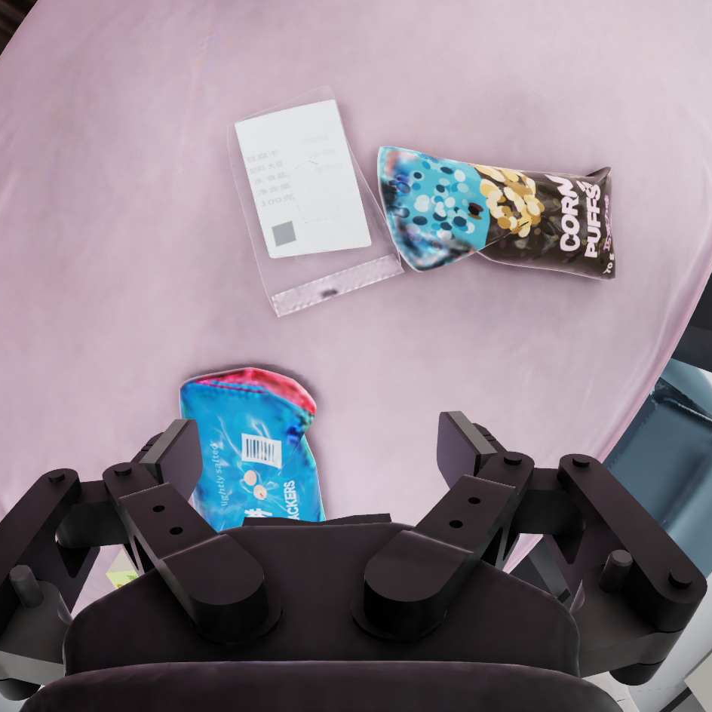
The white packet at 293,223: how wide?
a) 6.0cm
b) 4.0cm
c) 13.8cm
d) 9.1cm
d) 9.1cm
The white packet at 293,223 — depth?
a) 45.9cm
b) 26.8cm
b) 26.8cm
